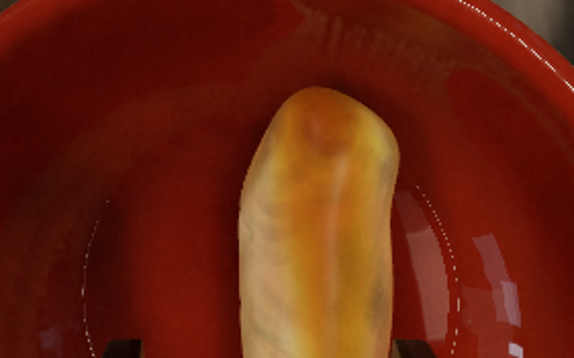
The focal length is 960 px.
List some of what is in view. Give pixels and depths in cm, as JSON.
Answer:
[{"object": "yellow bread roll", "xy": [295, 183], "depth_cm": 19.8}]

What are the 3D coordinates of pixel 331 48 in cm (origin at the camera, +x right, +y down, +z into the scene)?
(0.9, -2.7, 20.0)

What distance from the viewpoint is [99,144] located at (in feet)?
0.711

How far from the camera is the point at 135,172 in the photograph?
22.5cm

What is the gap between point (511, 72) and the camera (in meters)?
0.171

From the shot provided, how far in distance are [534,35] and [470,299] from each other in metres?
0.076

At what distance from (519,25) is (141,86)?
8.4 cm

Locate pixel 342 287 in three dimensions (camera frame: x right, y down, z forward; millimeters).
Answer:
(11, 22, 200)

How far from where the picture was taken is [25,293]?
0.724ft

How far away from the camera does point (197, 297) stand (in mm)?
228

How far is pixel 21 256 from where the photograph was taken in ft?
0.714

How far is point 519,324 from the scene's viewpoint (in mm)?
215

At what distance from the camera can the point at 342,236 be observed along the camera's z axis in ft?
0.653
